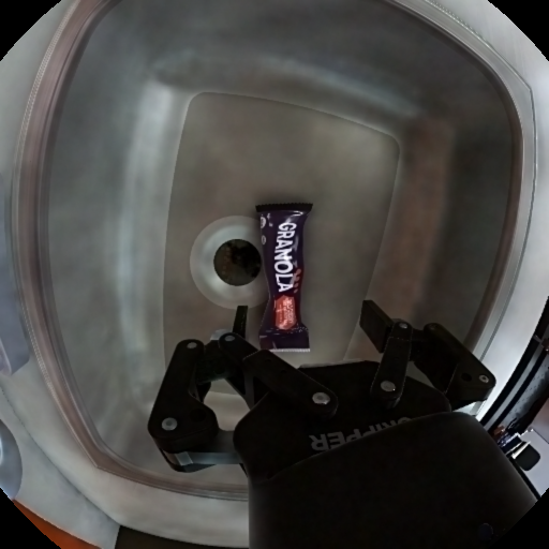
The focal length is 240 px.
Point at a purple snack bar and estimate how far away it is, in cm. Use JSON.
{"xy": [291, 218], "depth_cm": 19.4}
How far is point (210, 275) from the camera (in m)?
0.22
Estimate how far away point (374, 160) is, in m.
0.20
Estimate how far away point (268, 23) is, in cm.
10.4
